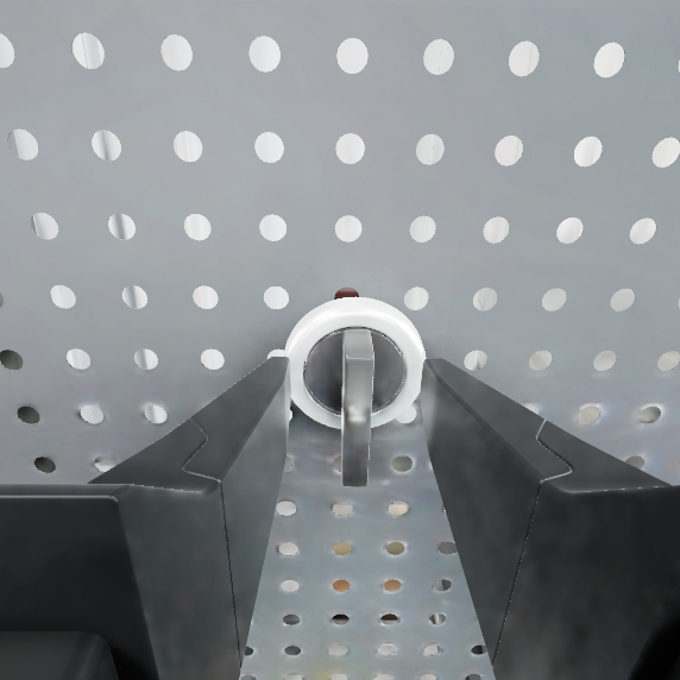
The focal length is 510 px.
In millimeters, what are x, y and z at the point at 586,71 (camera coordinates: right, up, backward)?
(46, 50, -96)

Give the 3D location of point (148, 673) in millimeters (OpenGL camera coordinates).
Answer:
(-17, -30, -45)

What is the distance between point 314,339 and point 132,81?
0.200 ft

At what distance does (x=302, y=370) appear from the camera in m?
0.12

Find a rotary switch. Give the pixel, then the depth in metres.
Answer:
(372, 360), 0.101 metres

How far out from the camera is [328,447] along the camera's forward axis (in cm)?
13.4

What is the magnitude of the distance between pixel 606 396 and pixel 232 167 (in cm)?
10.6

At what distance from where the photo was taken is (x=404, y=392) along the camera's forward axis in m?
0.12

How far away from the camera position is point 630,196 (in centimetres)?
10.7

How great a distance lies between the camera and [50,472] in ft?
0.46

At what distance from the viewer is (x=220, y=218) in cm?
10.7

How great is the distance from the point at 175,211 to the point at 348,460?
0.07 meters

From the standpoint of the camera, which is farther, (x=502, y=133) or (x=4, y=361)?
(x=4, y=361)

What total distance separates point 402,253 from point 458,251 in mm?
12

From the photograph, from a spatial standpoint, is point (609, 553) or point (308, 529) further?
point (308, 529)

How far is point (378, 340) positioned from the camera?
0.375 feet

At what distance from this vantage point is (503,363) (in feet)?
0.41
